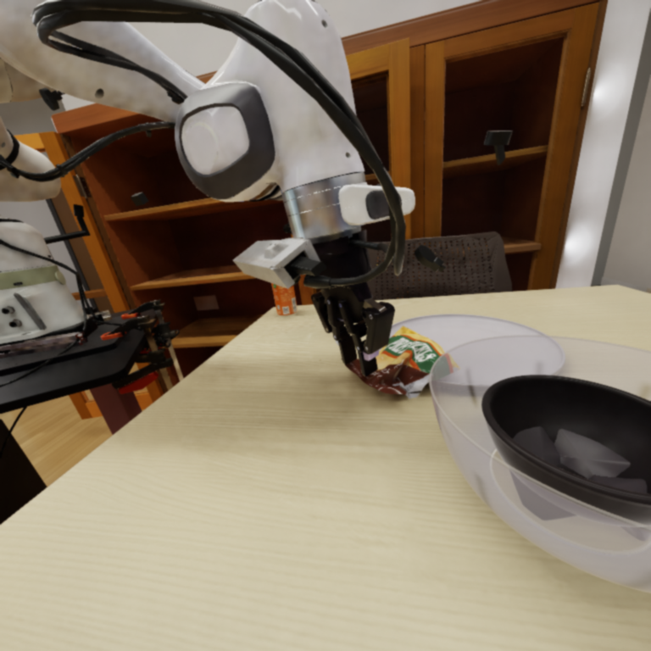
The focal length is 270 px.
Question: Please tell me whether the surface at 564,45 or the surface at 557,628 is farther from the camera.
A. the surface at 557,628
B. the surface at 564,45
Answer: B

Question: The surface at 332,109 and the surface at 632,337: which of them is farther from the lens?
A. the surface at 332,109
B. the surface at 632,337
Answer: B

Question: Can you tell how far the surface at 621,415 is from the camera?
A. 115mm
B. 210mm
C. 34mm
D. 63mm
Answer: B

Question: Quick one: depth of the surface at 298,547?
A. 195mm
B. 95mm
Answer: A

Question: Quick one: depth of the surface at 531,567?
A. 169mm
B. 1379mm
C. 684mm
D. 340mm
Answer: A

